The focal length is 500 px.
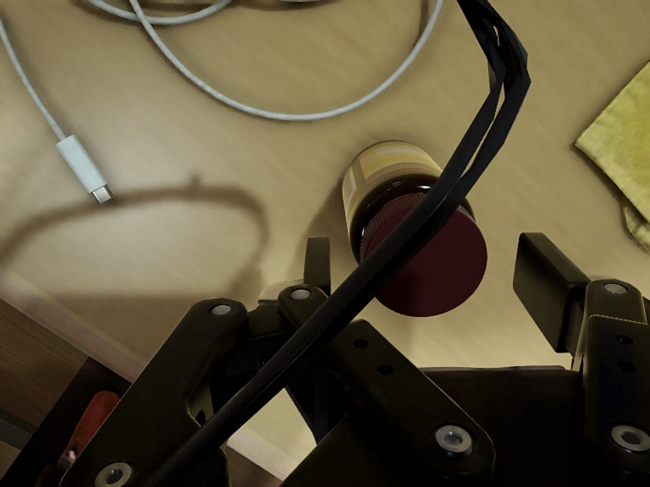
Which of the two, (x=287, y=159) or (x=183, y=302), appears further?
(x=183, y=302)

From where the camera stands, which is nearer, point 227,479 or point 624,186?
point 227,479

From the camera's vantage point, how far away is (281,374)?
6.2 cm

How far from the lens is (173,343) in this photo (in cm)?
10.4

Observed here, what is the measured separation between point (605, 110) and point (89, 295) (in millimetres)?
271

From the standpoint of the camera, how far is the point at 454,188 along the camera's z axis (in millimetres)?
71

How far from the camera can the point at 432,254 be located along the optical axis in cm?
16.0

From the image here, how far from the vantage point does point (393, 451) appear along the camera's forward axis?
0.078 meters

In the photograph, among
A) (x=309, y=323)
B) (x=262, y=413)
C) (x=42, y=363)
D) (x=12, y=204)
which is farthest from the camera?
(x=42, y=363)

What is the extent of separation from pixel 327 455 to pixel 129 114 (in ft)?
0.653

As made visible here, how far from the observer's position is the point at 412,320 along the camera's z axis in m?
0.275

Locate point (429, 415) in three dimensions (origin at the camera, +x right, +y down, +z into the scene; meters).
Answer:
(0.016, 0.027, 0.077)

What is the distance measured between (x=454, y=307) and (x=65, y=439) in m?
0.467

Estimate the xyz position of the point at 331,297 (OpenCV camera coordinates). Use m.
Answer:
(0.001, 0.007, 0.066)

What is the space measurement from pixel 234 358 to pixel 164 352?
1.9cm

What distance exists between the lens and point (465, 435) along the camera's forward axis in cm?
7.2

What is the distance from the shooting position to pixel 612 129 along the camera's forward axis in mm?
231
